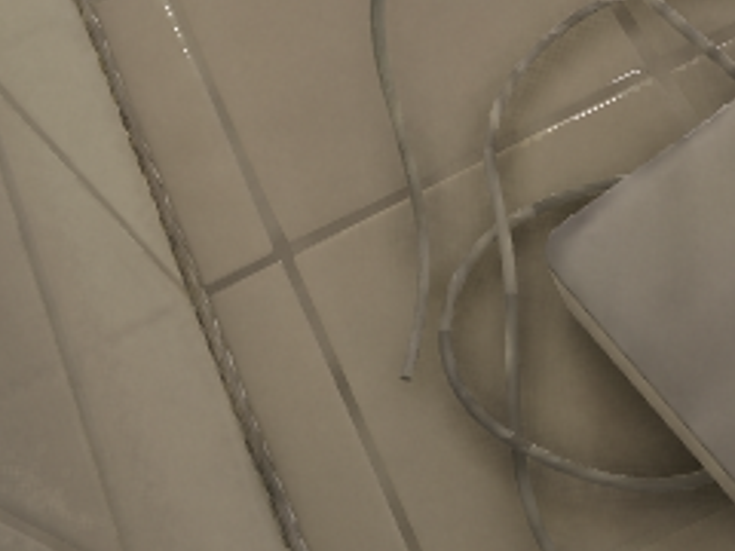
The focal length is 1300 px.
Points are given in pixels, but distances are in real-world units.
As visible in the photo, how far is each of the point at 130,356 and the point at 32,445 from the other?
7.4 cm

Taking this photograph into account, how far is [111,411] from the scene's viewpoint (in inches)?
8.86

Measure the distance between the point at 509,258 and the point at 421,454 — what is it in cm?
5.3

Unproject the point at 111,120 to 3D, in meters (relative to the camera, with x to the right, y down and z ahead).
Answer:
(-0.069, -0.042, 0.359)

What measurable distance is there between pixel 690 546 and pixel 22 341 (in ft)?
0.520

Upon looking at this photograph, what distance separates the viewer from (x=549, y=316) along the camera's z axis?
317 mm

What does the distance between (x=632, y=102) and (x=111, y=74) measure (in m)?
0.151

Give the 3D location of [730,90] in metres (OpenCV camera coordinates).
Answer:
(0.094, -0.048, 0.331)

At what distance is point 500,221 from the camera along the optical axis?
0.324 m

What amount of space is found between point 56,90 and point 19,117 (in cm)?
4.7

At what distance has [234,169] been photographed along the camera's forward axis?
360mm

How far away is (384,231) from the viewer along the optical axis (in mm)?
340

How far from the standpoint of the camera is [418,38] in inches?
14.30

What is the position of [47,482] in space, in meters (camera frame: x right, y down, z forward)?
(-0.043, 0.028, 0.180)

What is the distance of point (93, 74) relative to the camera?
36.6cm

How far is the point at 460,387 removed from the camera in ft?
1.016

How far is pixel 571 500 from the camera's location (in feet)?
0.973
